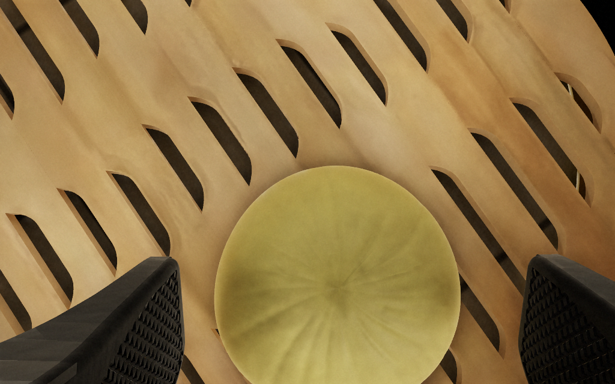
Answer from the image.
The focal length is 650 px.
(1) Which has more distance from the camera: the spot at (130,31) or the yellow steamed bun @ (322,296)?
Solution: Comparing the spot at (130,31) and the yellow steamed bun @ (322,296), the more distant object is the spot at (130,31).
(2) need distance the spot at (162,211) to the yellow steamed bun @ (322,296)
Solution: The direct distance between the spot at (162,211) and the yellow steamed bun @ (322,296) works out to 5.9 centimetres.
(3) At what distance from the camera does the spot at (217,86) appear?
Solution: The spot at (217,86) appears at a camera distance of 17.1 centimetres.
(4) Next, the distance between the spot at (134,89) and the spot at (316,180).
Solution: The vector from the spot at (134,89) to the spot at (316,180) has a length of 6.1 centimetres.
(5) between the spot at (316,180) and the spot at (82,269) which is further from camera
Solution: Of the spot at (316,180) and the spot at (82,269), the one with the larger depth is the spot at (82,269).
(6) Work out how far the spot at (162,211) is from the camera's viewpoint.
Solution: From the viewpoint of this photo, the spot at (162,211) is 16.8 centimetres away.
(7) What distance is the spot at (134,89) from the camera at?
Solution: The camera sees the spot at (134,89) at a depth of 17.1 centimetres.
